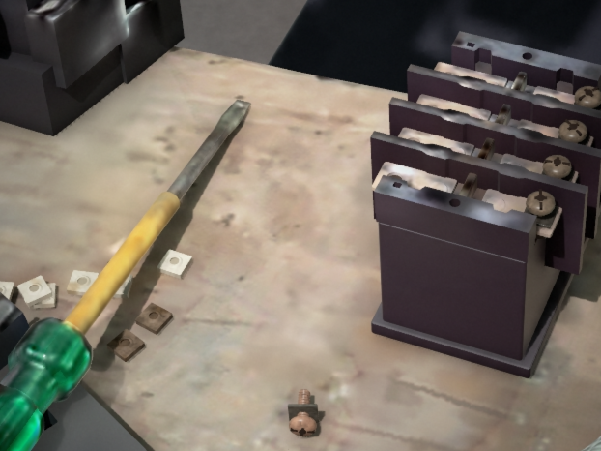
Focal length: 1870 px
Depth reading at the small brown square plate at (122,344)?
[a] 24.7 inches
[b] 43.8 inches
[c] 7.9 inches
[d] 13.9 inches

a

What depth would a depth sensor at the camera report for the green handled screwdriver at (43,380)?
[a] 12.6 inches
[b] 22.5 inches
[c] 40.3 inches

b

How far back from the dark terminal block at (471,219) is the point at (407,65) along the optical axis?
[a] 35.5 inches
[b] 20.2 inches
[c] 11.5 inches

b

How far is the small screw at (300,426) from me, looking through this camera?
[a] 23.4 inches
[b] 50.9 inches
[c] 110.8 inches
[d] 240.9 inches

a

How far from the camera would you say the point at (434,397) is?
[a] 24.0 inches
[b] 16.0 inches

a

